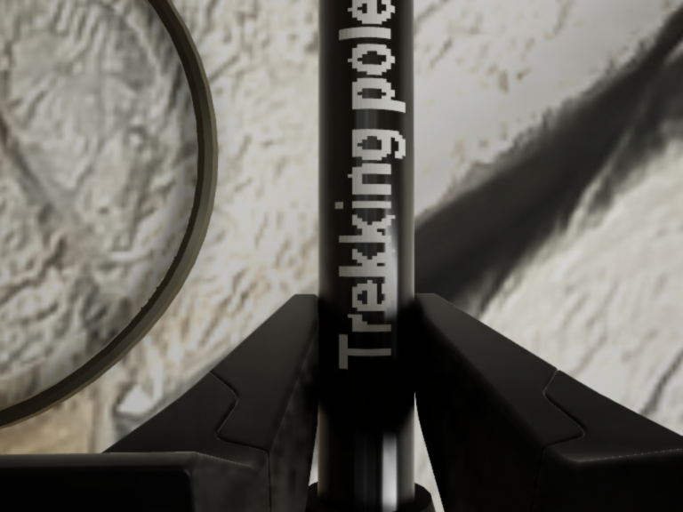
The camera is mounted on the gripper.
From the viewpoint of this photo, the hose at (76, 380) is 192 mm away.
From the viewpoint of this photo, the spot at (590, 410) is 67 mm away.
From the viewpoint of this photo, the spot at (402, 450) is 100 mm away.
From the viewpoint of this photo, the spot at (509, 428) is 67 mm away.
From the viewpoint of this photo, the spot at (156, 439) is 60 mm away.
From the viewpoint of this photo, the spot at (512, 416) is 66 mm away.
